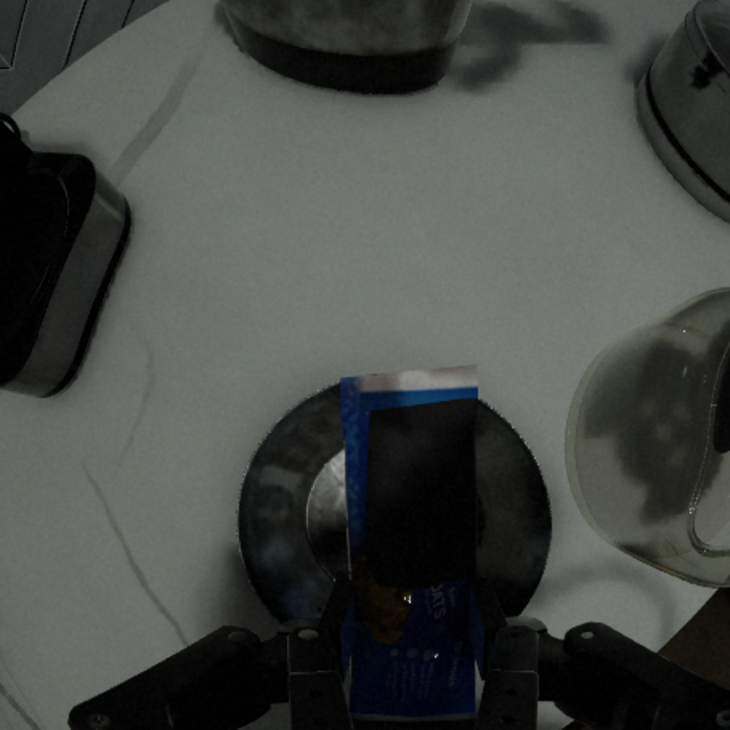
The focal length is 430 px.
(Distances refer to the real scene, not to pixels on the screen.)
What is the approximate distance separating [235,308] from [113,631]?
8.11 inches

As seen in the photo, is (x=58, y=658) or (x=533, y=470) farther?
(x=58, y=658)

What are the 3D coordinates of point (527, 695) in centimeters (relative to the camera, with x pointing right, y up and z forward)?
(3.0, -6.8, 6.6)

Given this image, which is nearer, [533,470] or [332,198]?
[533,470]

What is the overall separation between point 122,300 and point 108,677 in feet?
0.77

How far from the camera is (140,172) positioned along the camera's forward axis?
0.24 metres

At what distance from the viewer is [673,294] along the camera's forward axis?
7.90 inches

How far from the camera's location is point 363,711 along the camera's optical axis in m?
0.13

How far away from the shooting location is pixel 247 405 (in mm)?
209

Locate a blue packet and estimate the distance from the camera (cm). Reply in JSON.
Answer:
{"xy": [395, 642], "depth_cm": 13.2}

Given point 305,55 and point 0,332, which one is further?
point 305,55

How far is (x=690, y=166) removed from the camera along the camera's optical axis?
0.630 ft

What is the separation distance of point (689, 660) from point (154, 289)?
5.522 feet

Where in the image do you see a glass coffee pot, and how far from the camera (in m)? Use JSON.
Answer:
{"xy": [722, 467], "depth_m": 0.169}

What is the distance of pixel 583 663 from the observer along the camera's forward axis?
0.08 metres

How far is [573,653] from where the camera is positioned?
0.278ft

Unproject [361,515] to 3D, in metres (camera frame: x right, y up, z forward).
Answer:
(-0.002, -0.052, 0.142)

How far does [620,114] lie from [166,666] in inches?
14.16

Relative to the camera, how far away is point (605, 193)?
21.4 cm
